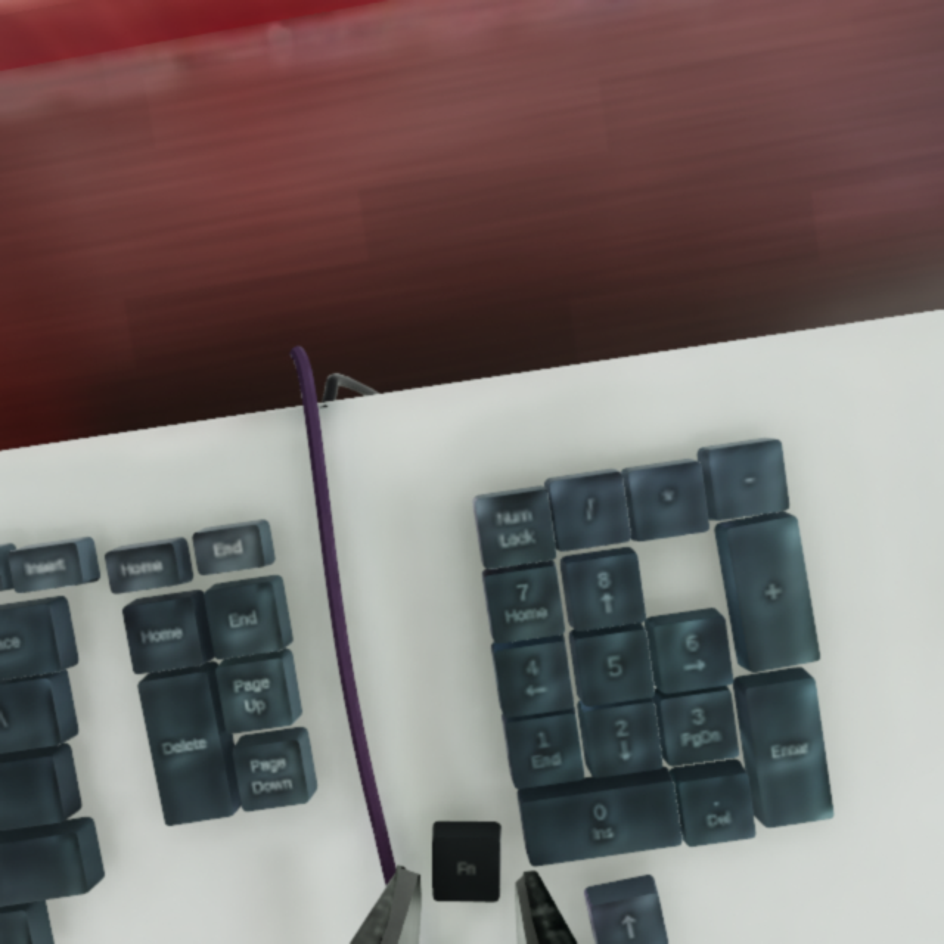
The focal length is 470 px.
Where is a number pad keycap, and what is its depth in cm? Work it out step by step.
Location: (611, 677)
Edge pixels: (574, 669), (650, 658)
Apparent size = √((650 - 574)² + (669 - 658)²) = 77 px
Real size ≈ 1.6 cm
Distance from the camera = focal length · real size / apparent size = 470 · 1.6 / 77 = 9.8 cm
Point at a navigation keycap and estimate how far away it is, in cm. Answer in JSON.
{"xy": [257, 699], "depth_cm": 10.1}
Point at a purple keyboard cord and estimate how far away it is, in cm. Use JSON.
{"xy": [326, 534], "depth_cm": 10.4}
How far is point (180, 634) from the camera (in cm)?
10.1
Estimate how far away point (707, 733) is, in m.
0.101
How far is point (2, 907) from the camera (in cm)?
10.5
